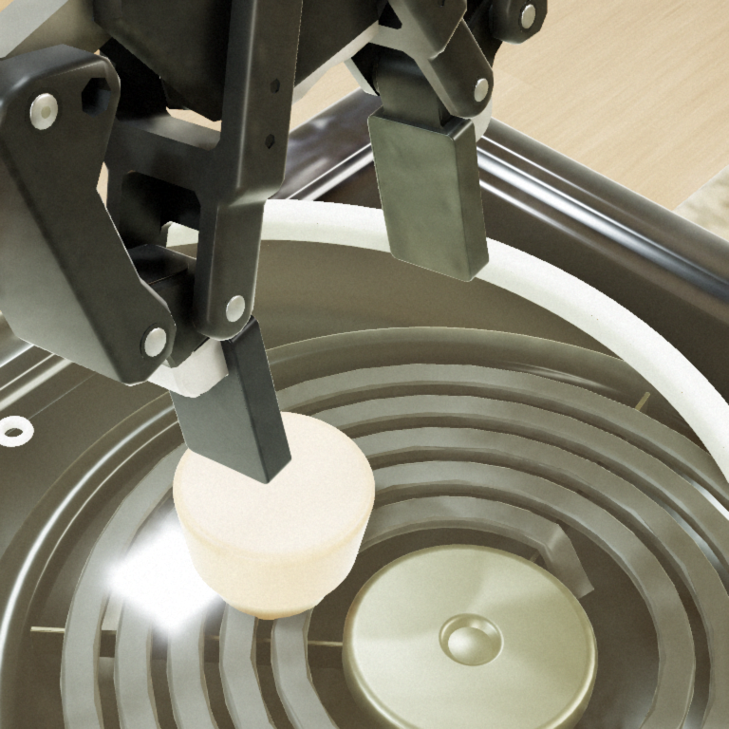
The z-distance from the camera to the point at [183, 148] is 264 millimetres.
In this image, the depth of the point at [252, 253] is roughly 271 millimetres.
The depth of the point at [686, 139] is 2063 millimetres.
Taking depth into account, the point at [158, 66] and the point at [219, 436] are 79 millimetres apart.
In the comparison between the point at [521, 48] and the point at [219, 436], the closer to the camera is the point at [219, 436].
